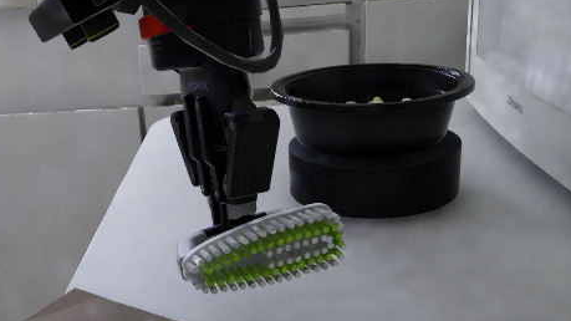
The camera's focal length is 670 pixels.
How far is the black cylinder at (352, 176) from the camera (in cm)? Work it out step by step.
Real size: about 14.7 cm
Endpoints: (289, 179), (460, 172)
Apparent size = sqrt((460 - 289)^2 + (179 - 172)^2) = 171 px
Distance = focal length * real size / apparent size = 670 * 14.7 / 171 = 57.6 cm
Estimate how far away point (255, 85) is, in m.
1.373
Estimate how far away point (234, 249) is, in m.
0.412
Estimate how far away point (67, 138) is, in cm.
145.8
